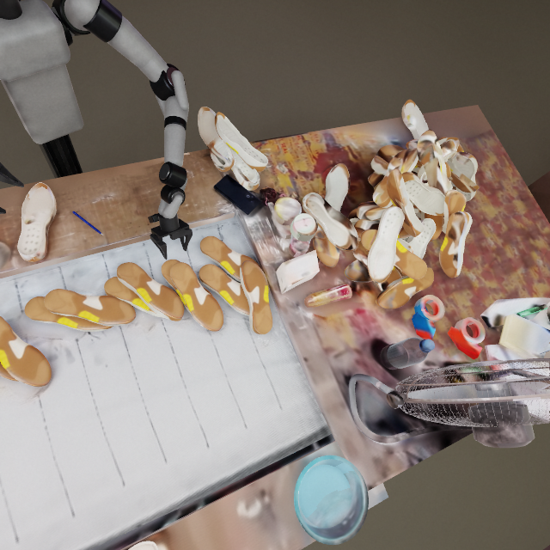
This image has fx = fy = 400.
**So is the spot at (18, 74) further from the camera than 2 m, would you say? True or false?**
False

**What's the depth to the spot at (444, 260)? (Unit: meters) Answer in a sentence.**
The range from the camera to the spot at (444, 260) is 1.54 m.

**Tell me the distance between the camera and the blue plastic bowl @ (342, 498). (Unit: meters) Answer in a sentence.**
The camera sees the blue plastic bowl @ (342, 498) at a depth of 1.23 m.

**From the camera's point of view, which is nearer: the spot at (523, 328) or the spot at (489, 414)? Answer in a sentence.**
In this photo, of the spot at (523, 328) and the spot at (489, 414), the one closer to the camera is the spot at (489, 414).

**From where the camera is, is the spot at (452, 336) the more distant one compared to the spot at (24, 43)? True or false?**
True

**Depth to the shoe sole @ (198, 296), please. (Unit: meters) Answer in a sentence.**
Looking through the camera, the shoe sole @ (198, 296) is about 1.33 m away.

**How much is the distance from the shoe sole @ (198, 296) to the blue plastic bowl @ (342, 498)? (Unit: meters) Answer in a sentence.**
The 3D distance between the shoe sole @ (198, 296) and the blue plastic bowl @ (342, 498) comes to 0.78 m.

